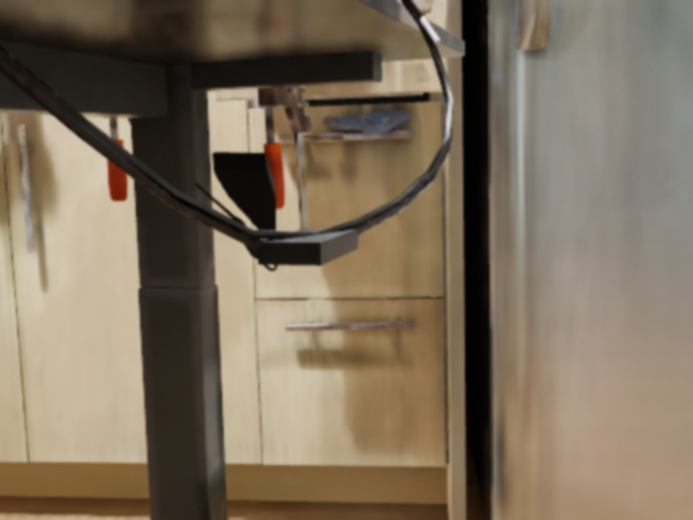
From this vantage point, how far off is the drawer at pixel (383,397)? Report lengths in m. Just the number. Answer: 1.37
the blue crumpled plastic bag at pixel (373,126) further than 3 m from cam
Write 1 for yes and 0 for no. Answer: 0
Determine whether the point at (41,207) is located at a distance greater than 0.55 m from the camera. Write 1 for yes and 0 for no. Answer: 1
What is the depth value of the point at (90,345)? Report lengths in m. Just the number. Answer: 1.40
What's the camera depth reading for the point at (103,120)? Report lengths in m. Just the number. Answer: 1.35
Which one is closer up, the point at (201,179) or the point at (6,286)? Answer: point at (201,179)
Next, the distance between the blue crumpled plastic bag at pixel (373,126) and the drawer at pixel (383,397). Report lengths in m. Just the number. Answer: 0.43
